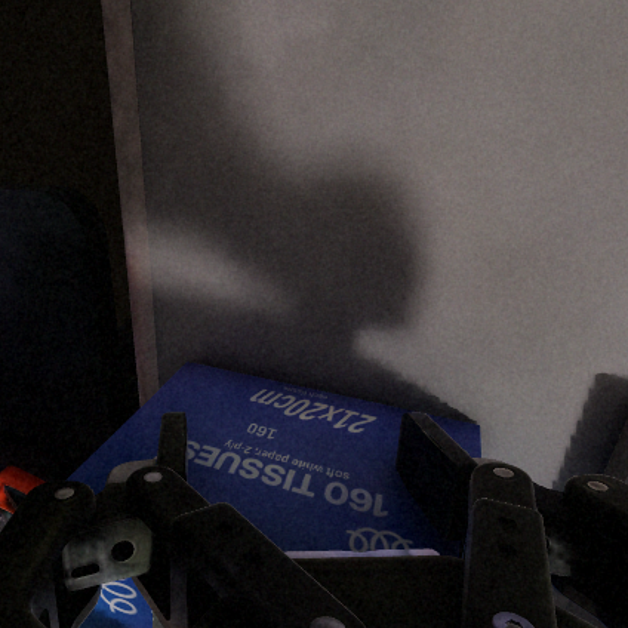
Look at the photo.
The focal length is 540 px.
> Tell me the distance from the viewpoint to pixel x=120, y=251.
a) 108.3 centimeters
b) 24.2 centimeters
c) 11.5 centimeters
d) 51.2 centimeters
a)
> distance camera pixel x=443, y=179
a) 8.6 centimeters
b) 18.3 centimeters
b)
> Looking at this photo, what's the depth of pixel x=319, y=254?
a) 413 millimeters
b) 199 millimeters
b)
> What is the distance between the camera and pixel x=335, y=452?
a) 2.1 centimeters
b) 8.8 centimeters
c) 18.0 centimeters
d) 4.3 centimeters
c)
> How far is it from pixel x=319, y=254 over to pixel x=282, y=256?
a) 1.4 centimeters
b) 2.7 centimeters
a)
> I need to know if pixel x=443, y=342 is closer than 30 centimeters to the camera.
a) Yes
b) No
a)
